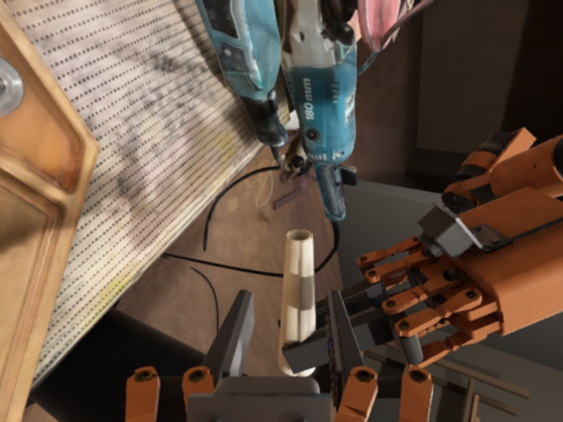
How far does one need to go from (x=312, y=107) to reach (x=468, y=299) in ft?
1.295

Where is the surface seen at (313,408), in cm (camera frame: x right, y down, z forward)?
(0.6, 3.7, 6.6)

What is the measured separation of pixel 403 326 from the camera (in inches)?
7.52

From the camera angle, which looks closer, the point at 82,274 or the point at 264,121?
the point at 82,274

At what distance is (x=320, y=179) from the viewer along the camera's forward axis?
653 mm

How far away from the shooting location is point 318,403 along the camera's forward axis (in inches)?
2.59

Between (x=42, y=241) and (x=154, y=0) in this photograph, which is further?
(x=154, y=0)

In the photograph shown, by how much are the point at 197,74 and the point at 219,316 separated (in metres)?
1.799

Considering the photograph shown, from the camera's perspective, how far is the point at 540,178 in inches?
13.52

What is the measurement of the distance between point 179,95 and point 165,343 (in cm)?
32.5

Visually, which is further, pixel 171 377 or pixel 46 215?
pixel 46 215

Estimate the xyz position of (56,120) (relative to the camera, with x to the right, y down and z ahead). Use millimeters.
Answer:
(-169, -68, 276)

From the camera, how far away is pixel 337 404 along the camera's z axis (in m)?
0.137

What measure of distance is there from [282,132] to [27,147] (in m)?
0.293

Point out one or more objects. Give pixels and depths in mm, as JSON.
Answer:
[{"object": "black cable", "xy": [270, 168], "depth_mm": 586}]

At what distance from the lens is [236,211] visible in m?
1.949

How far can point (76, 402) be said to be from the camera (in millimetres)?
445

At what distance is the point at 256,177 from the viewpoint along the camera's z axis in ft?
6.717
